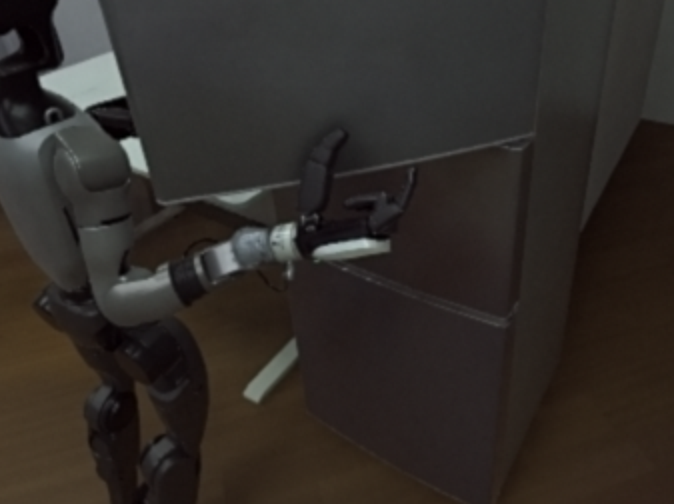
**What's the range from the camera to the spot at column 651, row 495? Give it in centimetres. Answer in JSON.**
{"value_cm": 147.7}

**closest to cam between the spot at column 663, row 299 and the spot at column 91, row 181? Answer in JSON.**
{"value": "spot at column 91, row 181"}

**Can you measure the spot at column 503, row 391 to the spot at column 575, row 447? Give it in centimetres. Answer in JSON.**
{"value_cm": 56.2}

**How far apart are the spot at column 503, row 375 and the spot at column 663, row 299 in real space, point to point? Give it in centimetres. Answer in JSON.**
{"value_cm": 114.9}

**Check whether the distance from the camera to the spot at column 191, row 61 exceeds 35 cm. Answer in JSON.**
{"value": true}

